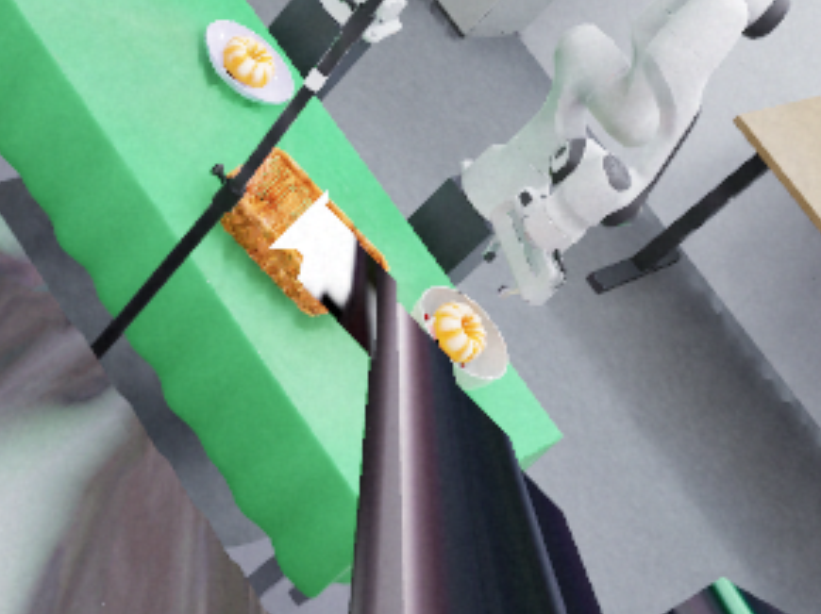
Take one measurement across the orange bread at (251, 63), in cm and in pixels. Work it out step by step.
Actual span ≈ 10.6 cm
Endpoints: (229, 41), (270, 81)
Apparent span = sqrt((270 - 229)^2 + (81 - 41)^2) = 57 px
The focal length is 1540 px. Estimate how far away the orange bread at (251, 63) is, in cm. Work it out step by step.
Depth = focal length * actual span / apparent span = 1540 * 10.6 / 57 = 286.4 cm
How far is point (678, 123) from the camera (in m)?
2.56
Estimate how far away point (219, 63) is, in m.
2.83
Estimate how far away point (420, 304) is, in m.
2.68
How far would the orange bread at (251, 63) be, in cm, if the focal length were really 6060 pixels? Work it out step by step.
Depth = focal length * actual span / apparent span = 6060 * 10.6 / 57 = 1126.9 cm
